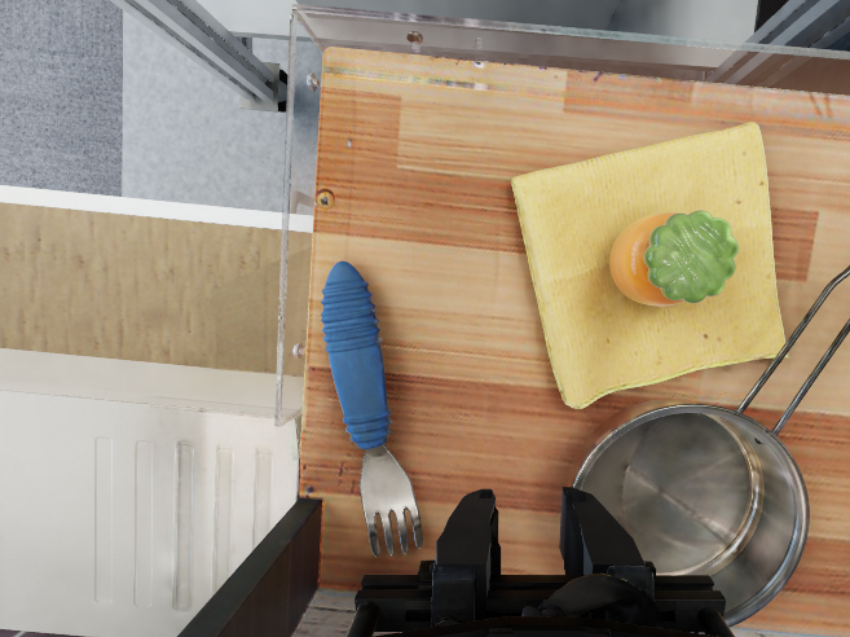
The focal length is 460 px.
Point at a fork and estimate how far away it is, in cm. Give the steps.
Pixel: (366, 398)
Endpoints: (336, 262), (391, 524)
Apparent size = √((391 - 336)² + (524 - 262)²) = 268 px
Actual size ≈ 12.5 cm
Depth = focal length × actual size / apparent size = 460 × 12.5 / 268 = 21.5 cm
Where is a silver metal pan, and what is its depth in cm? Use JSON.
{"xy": [748, 506], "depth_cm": 21.8}
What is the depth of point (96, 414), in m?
0.213
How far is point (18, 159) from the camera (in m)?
0.745
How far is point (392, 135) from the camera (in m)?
0.200
